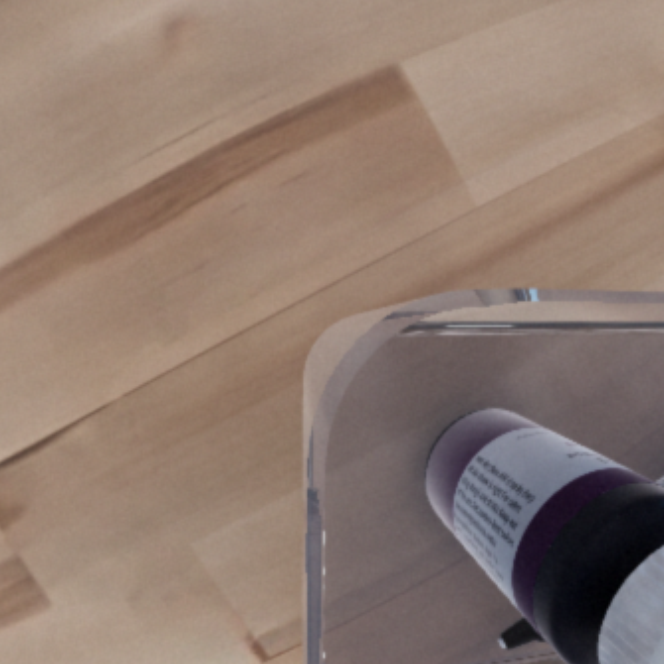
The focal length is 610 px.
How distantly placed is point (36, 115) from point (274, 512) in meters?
0.122

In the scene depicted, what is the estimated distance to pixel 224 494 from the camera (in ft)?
0.508

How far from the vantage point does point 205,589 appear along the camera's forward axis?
0.513 ft

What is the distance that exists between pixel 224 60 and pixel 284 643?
16.2 cm

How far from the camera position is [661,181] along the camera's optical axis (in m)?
0.167

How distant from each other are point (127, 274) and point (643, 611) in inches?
5.19

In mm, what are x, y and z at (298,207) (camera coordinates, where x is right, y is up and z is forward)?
(-8, 31, 151)

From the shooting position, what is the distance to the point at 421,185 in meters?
0.156

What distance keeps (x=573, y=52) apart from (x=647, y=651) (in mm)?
158

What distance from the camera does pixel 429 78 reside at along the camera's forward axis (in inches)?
6.04

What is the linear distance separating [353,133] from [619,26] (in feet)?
0.316

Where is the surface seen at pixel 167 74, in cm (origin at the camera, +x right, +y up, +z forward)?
(-4.2, 6.6, 14.3)

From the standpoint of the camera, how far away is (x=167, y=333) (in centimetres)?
14.9

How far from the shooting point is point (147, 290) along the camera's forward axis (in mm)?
148

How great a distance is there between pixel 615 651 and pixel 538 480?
3.9cm

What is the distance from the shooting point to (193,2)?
14.2 cm

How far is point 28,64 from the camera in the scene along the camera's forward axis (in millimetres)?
137

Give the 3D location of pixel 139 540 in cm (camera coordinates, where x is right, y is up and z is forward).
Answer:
(-5.1, -5.6, 15.3)
